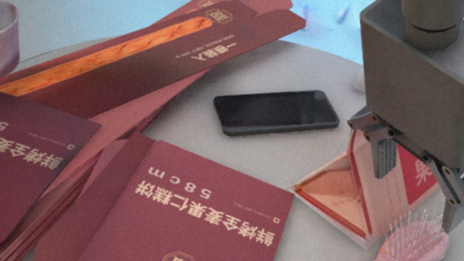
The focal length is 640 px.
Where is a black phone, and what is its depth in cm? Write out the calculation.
Pixel: (281, 117)
Opposite edges: (217, 116), (334, 109)
Size in the image = √((334 - 217)² + (116 - 109)²) = 117 px
True size ≈ 14.8 cm
Depth = focal length × true size / size in the image = 640 × 14.8 / 117 = 81.0 cm
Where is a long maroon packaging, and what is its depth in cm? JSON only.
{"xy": [144, 105], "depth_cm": 71.6}
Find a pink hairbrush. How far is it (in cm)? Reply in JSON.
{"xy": [418, 250], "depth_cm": 63.5}
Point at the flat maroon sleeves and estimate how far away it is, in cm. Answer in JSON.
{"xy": [155, 260], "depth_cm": 56.7}
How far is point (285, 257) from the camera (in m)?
0.624
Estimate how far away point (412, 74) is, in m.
0.426
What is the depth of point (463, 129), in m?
0.425
